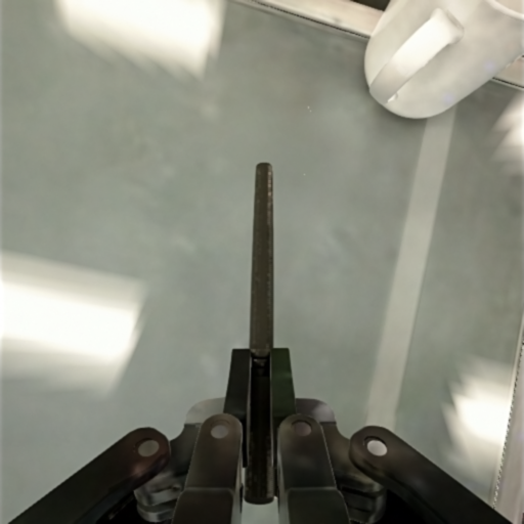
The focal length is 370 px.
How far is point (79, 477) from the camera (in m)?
0.09
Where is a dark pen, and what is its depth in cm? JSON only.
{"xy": [265, 296], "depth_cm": 14.8}
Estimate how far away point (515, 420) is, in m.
0.30
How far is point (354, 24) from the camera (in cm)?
30.3
